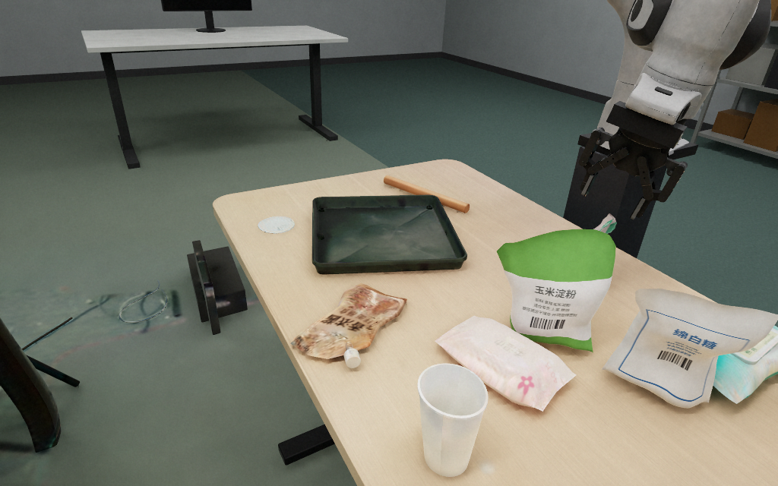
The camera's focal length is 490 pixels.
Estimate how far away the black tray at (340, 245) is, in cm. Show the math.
Real size ≈ 28.9 cm
Edges: (312, 236), (455, 231)
Size in pixels = √((455 − 312)² + (236 − 231)²) = 143 px
Distance = focal length × real size ÷ size in pixels = 490 × 28.9 ÷ 143 = 99.0 cm
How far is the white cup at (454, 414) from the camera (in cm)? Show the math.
Real size ≈ 11.9 cm
Edges: (450, 363), (460, 473)
Size in pixels = √((460 − 450)² + (473 − 363)²) = 110 px
Distance = focal length × real size ÷ size in pixels = 490 × 11.9 ÷ 110 = 53.0 cm
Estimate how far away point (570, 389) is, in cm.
67.1
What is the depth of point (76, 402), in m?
1.521
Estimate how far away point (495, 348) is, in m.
0.684
